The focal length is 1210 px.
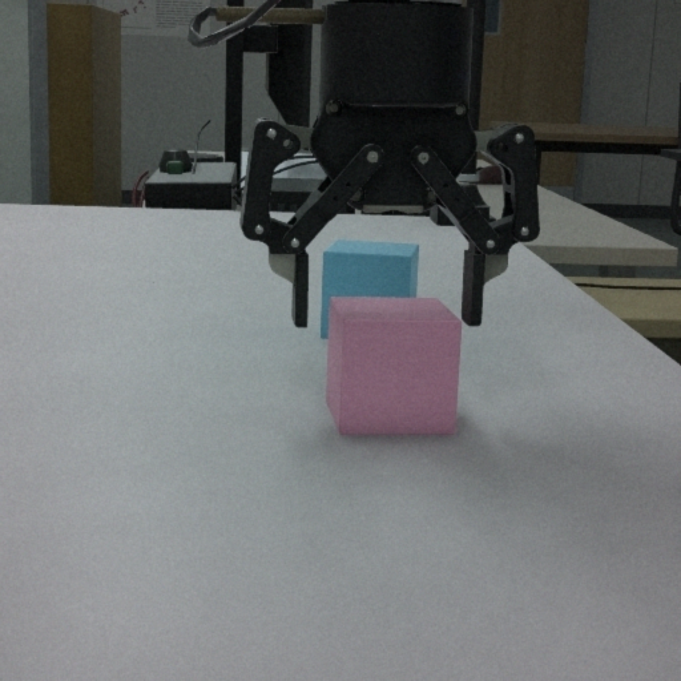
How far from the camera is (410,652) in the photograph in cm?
39.5

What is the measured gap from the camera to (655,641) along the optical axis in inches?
16.09

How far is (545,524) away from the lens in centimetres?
51.0

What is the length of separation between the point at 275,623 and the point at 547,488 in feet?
0.608

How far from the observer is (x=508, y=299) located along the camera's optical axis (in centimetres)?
100.0

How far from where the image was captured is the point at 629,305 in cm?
139.3

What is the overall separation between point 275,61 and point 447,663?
162.2 centimetres

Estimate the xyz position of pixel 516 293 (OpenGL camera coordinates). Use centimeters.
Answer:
(15.0, 4.0, -103.1)

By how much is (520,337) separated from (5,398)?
1.217 ft

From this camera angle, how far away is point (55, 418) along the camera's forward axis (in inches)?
24.90

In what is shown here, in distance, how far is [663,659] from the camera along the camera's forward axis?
397 millimetres

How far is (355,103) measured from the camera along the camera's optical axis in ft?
1.906

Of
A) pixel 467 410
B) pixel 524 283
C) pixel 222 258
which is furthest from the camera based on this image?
pixel 222 258

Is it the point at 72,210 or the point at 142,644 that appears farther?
the point at 72,210

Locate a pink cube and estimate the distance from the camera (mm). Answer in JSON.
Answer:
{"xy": [408, 365], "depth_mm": 615}

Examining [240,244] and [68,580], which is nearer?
[68,580]

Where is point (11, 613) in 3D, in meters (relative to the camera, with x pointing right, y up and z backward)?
(-0.112, -0.093, -0.412)

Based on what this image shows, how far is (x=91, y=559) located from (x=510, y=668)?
0.544 ft
